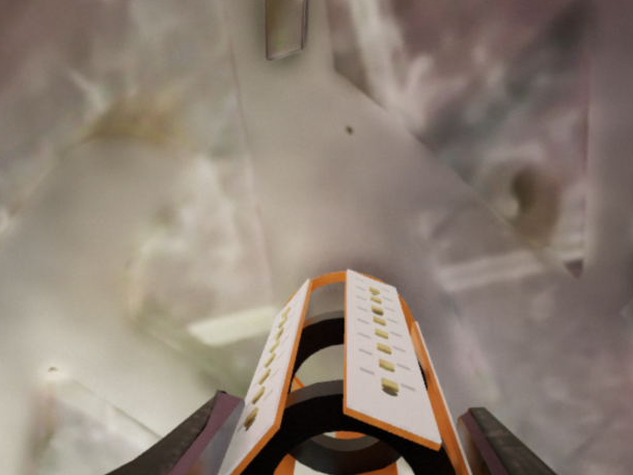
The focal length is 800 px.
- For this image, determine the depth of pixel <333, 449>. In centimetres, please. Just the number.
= 17.6
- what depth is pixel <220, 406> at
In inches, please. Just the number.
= 5.2
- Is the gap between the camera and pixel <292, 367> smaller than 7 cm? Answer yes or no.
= No.
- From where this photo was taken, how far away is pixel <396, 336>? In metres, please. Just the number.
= 0.162
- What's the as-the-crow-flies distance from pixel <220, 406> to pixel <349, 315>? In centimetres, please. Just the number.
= 4.1
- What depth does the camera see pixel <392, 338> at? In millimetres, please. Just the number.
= 159
